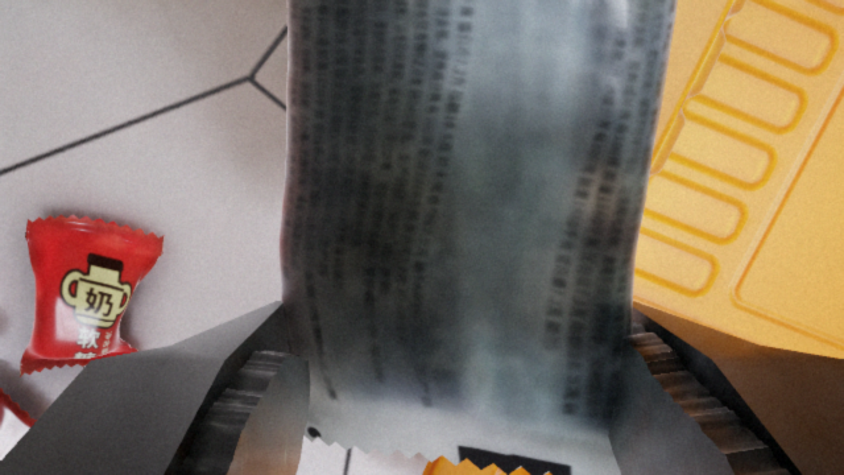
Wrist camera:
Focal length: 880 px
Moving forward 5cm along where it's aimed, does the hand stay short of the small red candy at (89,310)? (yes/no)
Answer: Yes.
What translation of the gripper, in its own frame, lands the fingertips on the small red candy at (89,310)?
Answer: Left by 8.0cm, then down by 3.1cm, then forward by 8.7cm.
